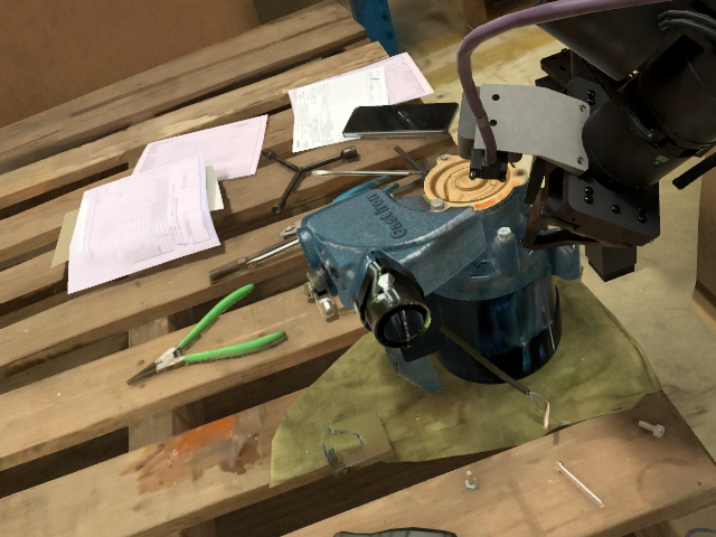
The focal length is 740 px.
Give me the range from the camera to the small tan block at 341,437.
Options: 33.6 centimeters | 66.0 centimeters | 24.0 centimeters | 47.1 centimeters
Answer:
66.0 centimeters
the depth at the black smartphone at 423,120?
Options: 403.7 centimeters | 105.2 centimeters | 164.7 centimeters | 257.9 centimeters
Answer:
105.2 centimeters
What depth would a depth sensor at the camera report for the surface at 469,118?
Options: 45.7 centimeters | 28.7 centimeters
Answer:
45.7 centimeters
Along the viewing direction, how far away is the surface at 406,332?
Options: 89.8 centimeters | 53.0 centimeters | 31.3 centimeters | 152.1 centimeters
Answer:
53.0 centimeters
Tell me if the surface at 364,418 is farther away than the green handled pliers at 171,360.
Options: No | Yes
Answer:
No
